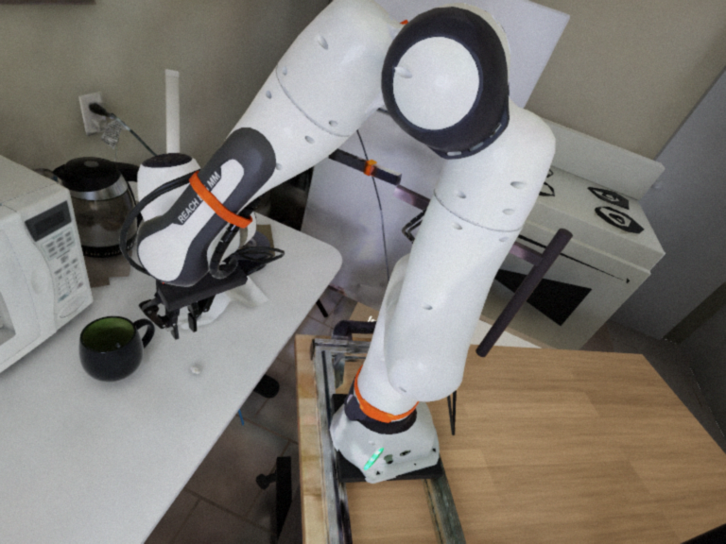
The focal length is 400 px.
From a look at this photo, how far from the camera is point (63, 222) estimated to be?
725 mm

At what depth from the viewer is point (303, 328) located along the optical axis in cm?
200.6

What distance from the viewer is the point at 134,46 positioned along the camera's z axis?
1.186 metres

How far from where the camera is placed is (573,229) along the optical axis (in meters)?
1.686

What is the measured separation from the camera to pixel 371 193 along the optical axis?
182.5 cm

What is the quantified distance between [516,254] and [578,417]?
479 millimetres

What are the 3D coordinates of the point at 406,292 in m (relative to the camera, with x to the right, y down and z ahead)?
(0.054, 0.025, 0.495)

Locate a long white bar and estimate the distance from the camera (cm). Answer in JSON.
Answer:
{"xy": [175, 105], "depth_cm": 107.4}

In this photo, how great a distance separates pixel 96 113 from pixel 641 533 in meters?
1.696

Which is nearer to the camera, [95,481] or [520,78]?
[95,481]

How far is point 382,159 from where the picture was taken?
172.1cm

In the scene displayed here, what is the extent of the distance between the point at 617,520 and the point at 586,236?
115.5 centimetres

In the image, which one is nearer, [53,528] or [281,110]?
[281,110]

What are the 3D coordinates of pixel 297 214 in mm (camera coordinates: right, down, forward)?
(-432, -376, 2611)

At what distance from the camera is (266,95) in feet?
1.394

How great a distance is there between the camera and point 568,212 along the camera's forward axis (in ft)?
5.480

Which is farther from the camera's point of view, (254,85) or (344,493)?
(254,85)

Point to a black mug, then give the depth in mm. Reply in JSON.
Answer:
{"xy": [102, 346], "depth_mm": 800}

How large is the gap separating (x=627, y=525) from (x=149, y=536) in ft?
4.250
